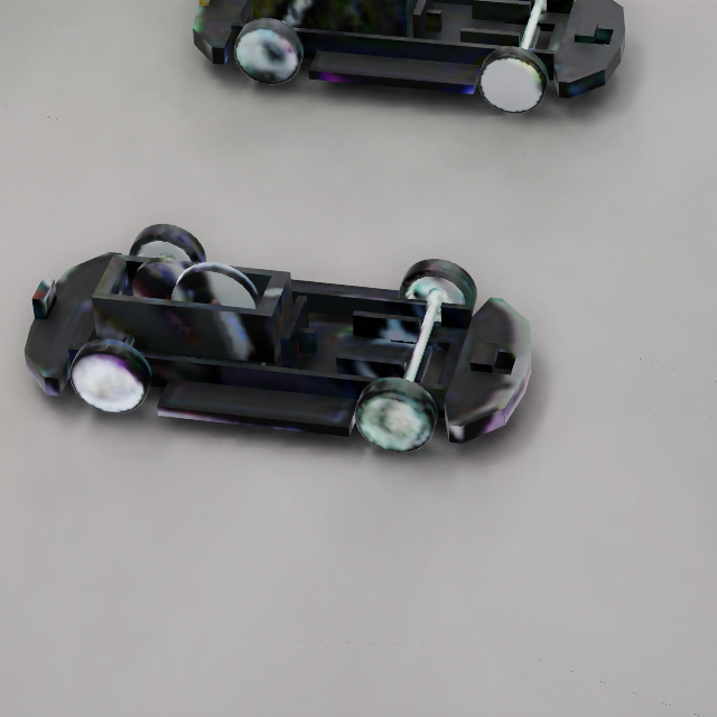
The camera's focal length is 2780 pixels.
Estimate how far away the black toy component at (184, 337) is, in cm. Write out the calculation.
Physical size ≈ 2.0 cm
Opposite edges: (91, 299), (238, 359)
Size in pixels = √((238 − 91)² + (359 − 299)²) = 159 px
Depth = focal length × physical size ÷ size in pixels = 2780 × 2.0 ÷ 159 = 35.0 cm
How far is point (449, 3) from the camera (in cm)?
43.3
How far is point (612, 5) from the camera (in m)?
0.429
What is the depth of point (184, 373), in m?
0.359
